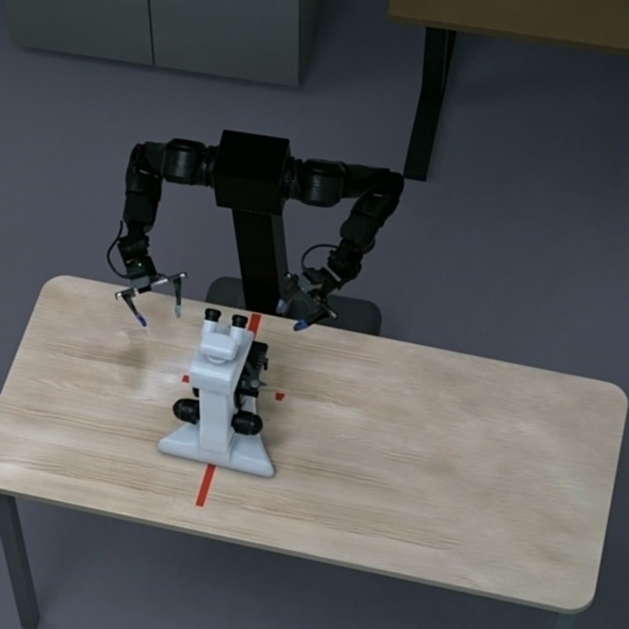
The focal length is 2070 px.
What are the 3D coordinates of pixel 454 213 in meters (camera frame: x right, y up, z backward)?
(0.407, 0.294, -6.011)

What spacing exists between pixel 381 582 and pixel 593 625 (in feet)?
1.800

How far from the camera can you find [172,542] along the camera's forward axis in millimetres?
5365

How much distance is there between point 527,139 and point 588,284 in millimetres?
557

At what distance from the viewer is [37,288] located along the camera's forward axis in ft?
19.160

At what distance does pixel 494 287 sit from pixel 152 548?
4.131ft

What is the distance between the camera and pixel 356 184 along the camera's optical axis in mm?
4572

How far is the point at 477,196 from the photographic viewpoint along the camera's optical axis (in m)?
6.049

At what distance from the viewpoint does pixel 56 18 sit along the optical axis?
6.191 metres

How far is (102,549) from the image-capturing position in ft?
17.557

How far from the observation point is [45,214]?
19.674 ft

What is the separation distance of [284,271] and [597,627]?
48.53 inches

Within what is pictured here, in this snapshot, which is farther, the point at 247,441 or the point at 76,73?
the point at 76,73

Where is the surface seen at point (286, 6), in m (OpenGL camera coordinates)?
(-0.081, 0.889, -5.960)

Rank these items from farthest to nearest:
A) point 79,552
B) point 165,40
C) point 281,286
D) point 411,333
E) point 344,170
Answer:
point 165,40
point 411,333
point 79,552
point 281,286
point 344,170

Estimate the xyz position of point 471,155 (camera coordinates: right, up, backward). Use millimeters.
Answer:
(467, 474, -6141)

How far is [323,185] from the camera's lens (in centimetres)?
448.0

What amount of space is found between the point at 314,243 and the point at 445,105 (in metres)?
0.661

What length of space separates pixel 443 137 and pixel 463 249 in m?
0.426

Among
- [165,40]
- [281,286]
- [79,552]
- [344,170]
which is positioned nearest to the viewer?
[344,170]

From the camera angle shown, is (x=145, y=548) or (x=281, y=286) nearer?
(x=281, y=286)

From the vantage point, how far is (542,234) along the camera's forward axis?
5967mm

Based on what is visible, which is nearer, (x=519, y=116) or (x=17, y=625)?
(x=17, y=625)
